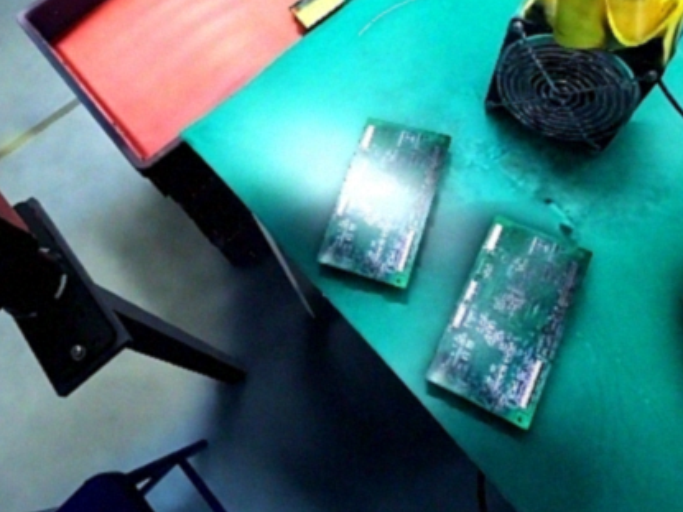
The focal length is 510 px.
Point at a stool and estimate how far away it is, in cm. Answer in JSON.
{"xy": [114, 504], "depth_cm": 71.2}
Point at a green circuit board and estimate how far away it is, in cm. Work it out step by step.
Position in the image: (532, 272)
Endpoints: (475, 403), (543, 232)
Size in pixels = sqrt((543 - 475)^2 + (403 - 232)^2) = 184 px
True size ≈ 16.3 cm
Distance from the camera = focal length * true size / size in pixels = 510 * 16.3 / 184 = 45.2 cm
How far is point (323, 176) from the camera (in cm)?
52.8
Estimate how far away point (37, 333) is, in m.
0.49
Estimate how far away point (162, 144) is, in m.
0.84
